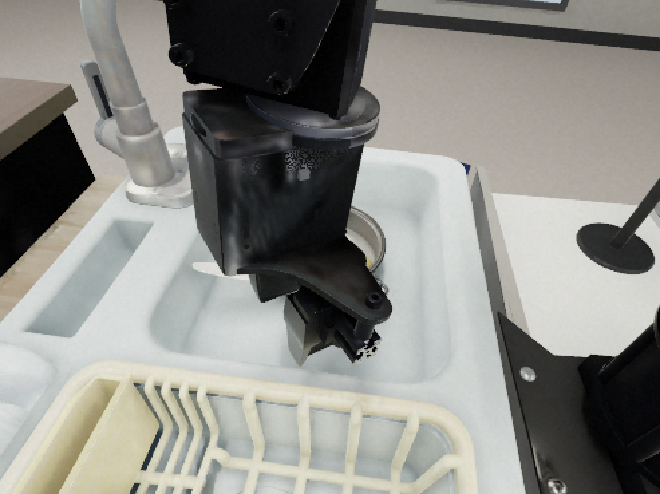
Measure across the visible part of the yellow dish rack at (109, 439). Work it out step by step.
Actual size ≈ 18.8 cm
Edges: (23, 447), (473, 447)
Size in the image = 473 - 23 = 450 px
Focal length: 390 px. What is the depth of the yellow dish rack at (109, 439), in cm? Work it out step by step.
Distance from the camera = focal length × actual size / size in the image = 390 × 18.8 / 450 = 16.3 cm
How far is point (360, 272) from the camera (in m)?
0.132
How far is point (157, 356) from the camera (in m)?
0.196
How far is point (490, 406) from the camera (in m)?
0.188
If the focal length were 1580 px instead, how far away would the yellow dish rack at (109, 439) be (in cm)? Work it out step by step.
Distance from the camera = focal length × actual size / size in the image = 1580 × 18.8 / 450 = 66.0 cm
